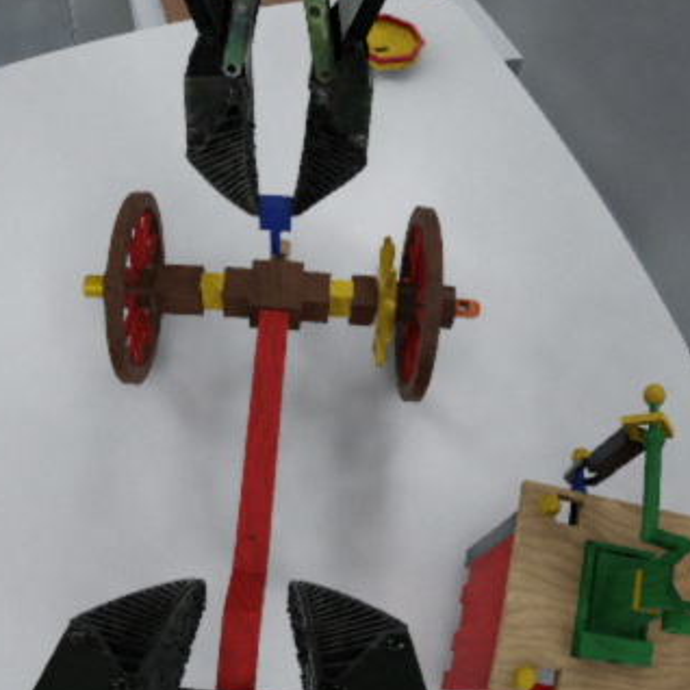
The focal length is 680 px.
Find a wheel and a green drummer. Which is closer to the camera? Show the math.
Wheel: at (415, 333), depth ≈ 32.9 cm
Green drummer: at (619, 591), depth ≈ 20.7 cm
Depths: 20.7 < 32.9
Closer to the camera: green drummer
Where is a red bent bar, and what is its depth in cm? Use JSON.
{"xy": [257, 478], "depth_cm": 29.4}
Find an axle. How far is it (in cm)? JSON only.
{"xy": [263, 291], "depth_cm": 33.1}
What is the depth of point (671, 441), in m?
0.364
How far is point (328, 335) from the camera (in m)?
0.391
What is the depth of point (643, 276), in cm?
41.4
